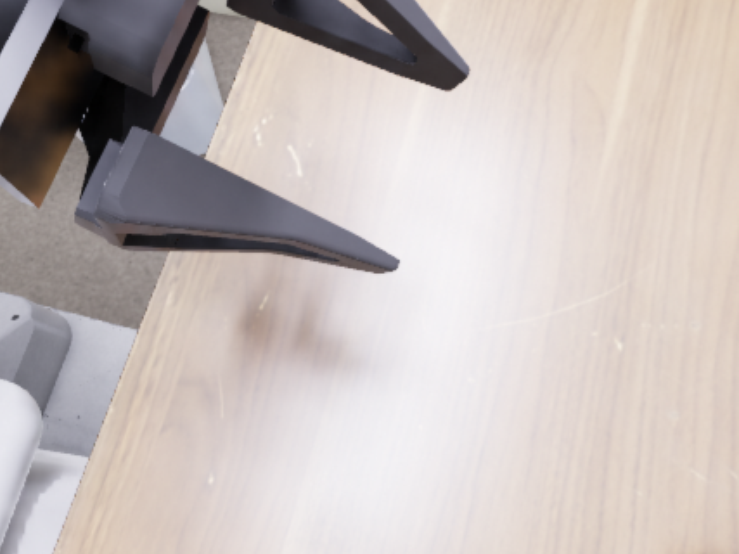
Prompt: Can you tell how far point (288, 362) is from the camera?
Response: 340 millimeters

Prompt: How long would a straight line from point (286, 400) to point (450, 246) be?
Response: 116 millimeters

Prompt: If I'm looking through this camera, how far away is point (286, 400)?
Response: 334 millimeters

Prompt: For this image, determine the depth of point (450, 246).
Response: 351 millimeters

Prompt: How far is point (232, 319) from me, looking through this camera?
Response: 350 millimeters

Prompt: Measure the straight-line distance from point (288, 362) to point (597, 158).
Response: 196 millimeters

Prompt: Is point (597, 158) at less than 300 millimeters from the camera? Yes or no?
Response: no

Prompt: How far off is point (642, 359) from whoever took this picture?
Response: 326 millimeters

